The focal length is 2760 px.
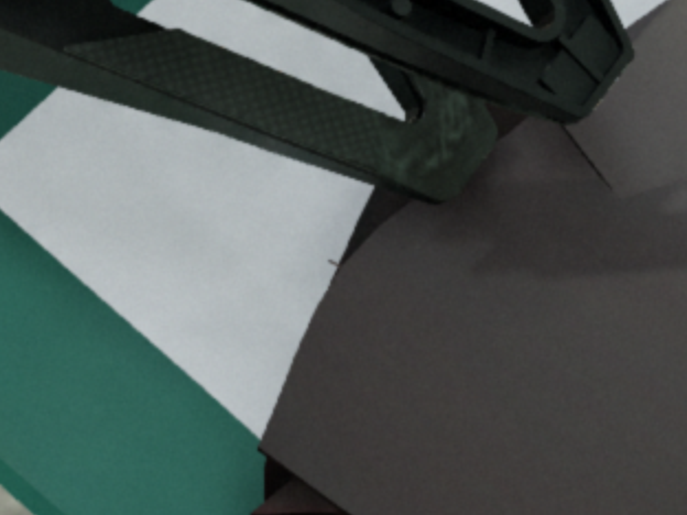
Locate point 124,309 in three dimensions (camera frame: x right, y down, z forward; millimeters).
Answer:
(-38, 9, 481)

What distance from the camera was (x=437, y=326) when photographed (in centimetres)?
39.5

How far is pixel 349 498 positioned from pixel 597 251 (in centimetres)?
5.2

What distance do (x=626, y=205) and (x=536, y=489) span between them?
0.046m

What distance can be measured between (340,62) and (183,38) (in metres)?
0.111

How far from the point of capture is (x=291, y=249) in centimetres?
48.5

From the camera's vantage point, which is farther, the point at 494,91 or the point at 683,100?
the point at 683,100

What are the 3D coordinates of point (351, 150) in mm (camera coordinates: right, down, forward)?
(1, -15, 394)

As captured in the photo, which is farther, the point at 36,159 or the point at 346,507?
the point at 36,159

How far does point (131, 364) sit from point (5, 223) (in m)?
0.036

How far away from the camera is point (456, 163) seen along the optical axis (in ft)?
1.319

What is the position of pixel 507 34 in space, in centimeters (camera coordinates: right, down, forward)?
(2.1, -2.9, 35.8)

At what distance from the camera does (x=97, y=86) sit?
39.5 centimetres

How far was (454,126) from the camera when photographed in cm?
40.2

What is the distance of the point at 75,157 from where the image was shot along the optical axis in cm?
49.3

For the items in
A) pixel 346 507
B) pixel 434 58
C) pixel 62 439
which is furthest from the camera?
pixel 62 439

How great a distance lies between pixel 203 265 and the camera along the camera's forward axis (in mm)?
484

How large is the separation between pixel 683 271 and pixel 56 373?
0.127 meters

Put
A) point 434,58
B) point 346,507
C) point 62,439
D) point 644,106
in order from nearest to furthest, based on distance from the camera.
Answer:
point 434,58 < point 346,507 < point 644,106 < point 62,439

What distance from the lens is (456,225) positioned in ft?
1.321

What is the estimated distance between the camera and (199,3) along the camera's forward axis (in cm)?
50.5

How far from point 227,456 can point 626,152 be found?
0.101 metres

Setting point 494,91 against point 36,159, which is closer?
point 494,91
